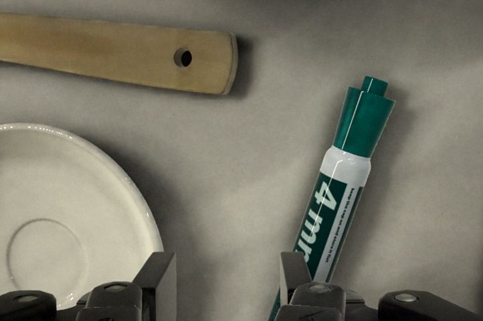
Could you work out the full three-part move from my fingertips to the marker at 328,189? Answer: 35 mm to the right / 24 mm up / 31 mm forward
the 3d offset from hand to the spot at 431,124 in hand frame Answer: 74 mm to the right / 47 mm up / 40 mm forward
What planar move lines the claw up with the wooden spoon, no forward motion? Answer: 60 mm to the left / 81 mm up
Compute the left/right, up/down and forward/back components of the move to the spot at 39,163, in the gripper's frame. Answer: 82 mm to the left / 30 mm up / 67 mm forward
